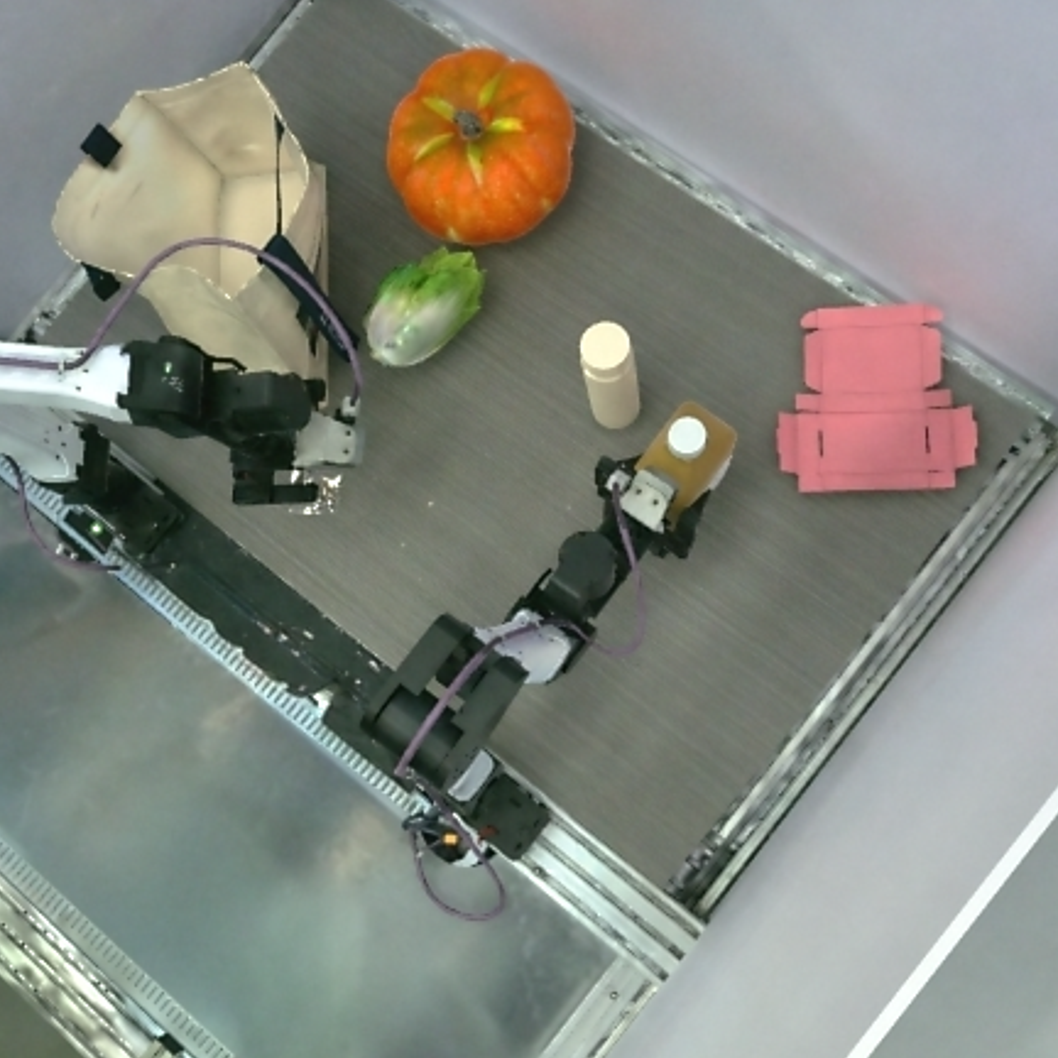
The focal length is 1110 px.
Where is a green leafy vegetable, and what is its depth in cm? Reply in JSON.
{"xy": [420, 297], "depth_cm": 134.0}
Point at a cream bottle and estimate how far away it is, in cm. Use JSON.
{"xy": [606, 397], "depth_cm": 127.0}
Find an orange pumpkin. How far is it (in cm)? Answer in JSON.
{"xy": [510, 172], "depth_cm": 131.6}
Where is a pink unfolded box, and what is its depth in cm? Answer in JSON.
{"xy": [877, 348], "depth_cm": 134.1}
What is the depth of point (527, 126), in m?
1.316
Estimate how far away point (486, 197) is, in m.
1.329
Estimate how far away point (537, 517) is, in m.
1.378
